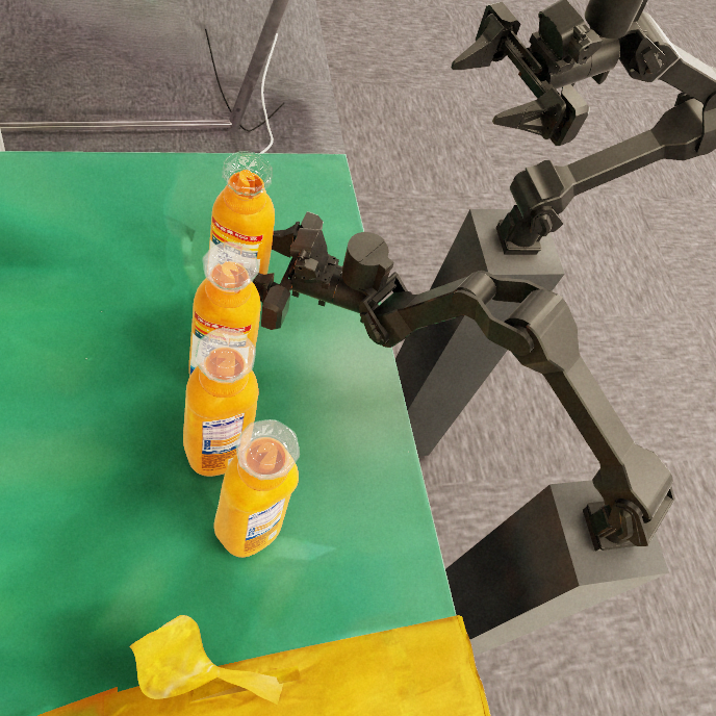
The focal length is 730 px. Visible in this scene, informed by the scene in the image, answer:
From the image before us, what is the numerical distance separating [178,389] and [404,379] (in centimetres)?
67.9

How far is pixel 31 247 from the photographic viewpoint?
3.835 feet

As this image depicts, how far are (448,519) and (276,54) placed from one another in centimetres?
174.1

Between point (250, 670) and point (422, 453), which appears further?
point (422, 453)

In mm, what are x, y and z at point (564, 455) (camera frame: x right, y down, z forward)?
(577, 270, 2034)

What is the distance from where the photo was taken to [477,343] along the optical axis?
141.4cm

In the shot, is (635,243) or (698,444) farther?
(635,243)

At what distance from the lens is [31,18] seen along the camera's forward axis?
243.9 centimetres

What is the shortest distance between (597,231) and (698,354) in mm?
530

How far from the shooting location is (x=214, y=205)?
986 mm

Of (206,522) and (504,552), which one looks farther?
(504,552)

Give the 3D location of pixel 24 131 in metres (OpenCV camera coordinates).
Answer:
(-0.998, -0.680, 2.205)

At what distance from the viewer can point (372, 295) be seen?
1.012 metres

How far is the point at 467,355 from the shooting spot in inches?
57.19

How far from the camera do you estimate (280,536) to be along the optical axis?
3.366ft

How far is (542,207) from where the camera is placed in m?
1.111

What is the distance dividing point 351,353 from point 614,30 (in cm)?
60.3
